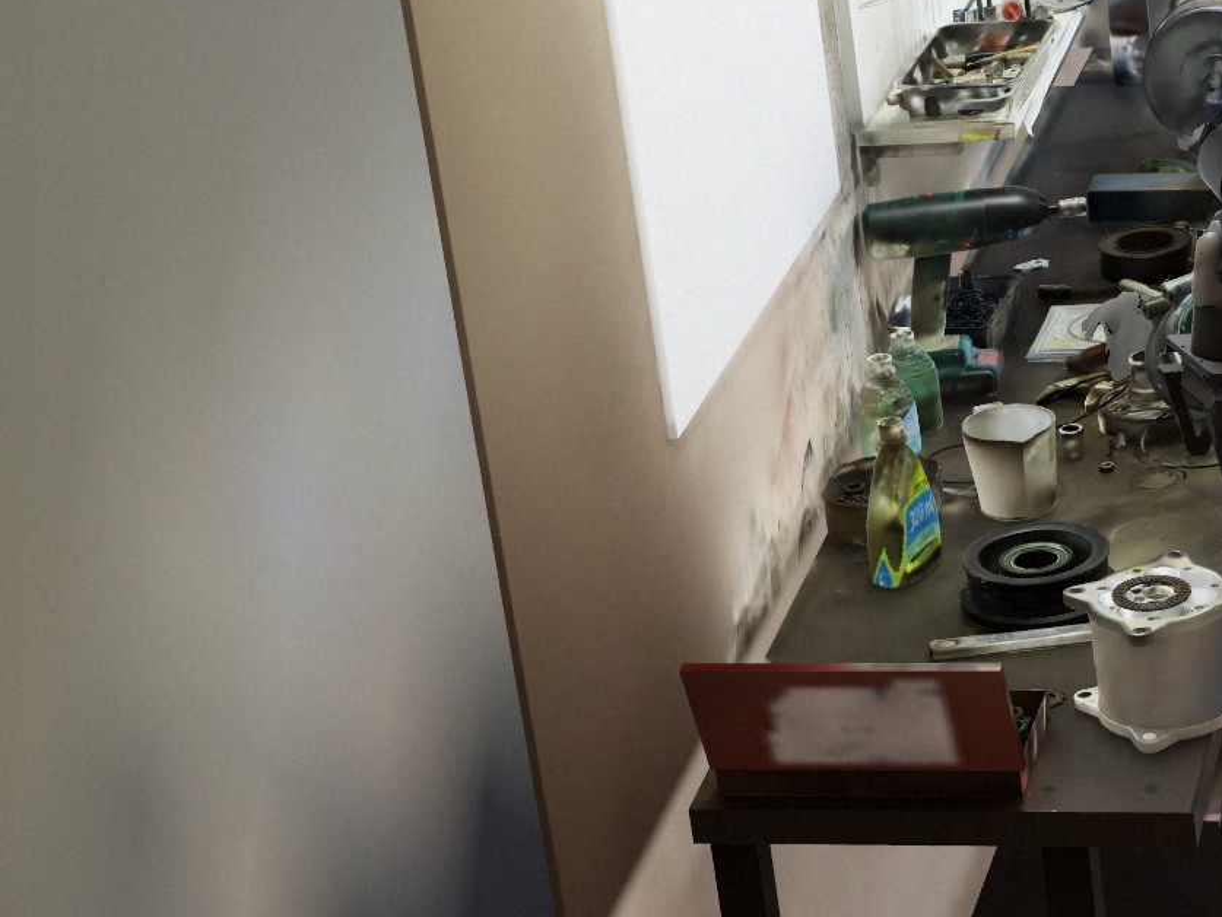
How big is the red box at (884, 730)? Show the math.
Physical size ≈ 29.1 cm
Edge pixels: (697, 730), (1047, 730)
Size in pixels = 1047 − 697 = 350 px
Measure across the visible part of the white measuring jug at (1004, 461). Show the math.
Physical size ≈ 8.1 cm
Edge pixels: (969, 462), (1055, 460)
Size in pixels = √((1055 − 969)² + (462 − 460)²) = 86 px
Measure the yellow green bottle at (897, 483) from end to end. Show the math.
Physical size ≈ 15.5 cm
Edge pixels: (890, 417), (909, 585)
Size in pixels = √((909 − 890)² + (585 − 417)²) = 169 px
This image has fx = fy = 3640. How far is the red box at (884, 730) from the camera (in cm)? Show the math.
Distance = focal length × physical size / size in pixels = 3640 × 29.1 / 350 = 302.6 cm
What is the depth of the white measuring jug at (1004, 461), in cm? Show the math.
Distance = focal length × physical size / size in pixels = 3640 × 8.1 / 86 = 342.8 cm
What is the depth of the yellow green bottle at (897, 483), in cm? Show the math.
Distance = focal length × physical size / size in pixels = 3640 × 15.5 / 169 = 333.8 cm
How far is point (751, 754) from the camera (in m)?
2.97
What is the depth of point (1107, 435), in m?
3.61
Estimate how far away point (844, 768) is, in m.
2.96
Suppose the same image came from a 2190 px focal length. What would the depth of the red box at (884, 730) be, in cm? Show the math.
Distance = focal length × physical size / size in pixels = 2190 × 29.1 / 350 = 182.1 cm
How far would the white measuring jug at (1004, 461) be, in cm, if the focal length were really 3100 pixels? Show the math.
Distance = focal length × physical size / size in pixels = 3100 × 8.1 / 86 = 292.0 cm
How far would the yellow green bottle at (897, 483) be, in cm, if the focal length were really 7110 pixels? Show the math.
Distance = focal length × physical size / size in pixels = 7110 × 15.5 / 169 = 652.1 cm
